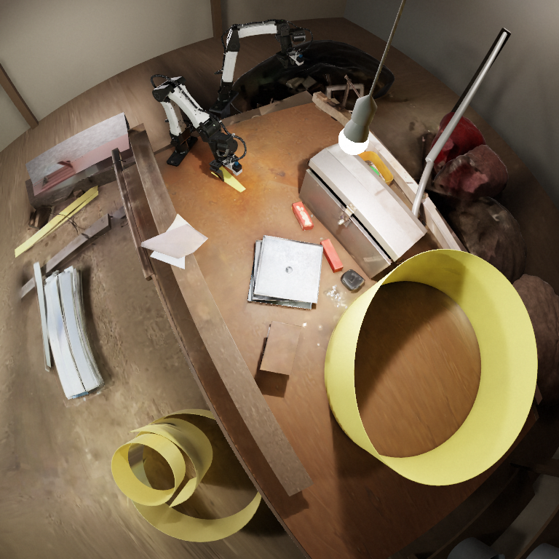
Camera-to-silver metal plate @ (303, 257) range?
1073 mm.
Does the camera see the wide yellow ring @ (474, 292) at a greater distance than the narrow strip @ (42, 302)? True or false?
False.
The rusty girder offcut @ (277, 340) from the pinkish-grey offcut @ (167, 245), distance?
521 mm.
I want to know how far the wide yellow ring @ (474, 292) is from the narrow strip @ (42, 302).
2663 mm.
How do the rusty girder offcut @ (277, 340) and the spot at pixel (194, 517) compare, which is closer to the camera?
The rusty girder offcut @ (277, 340).
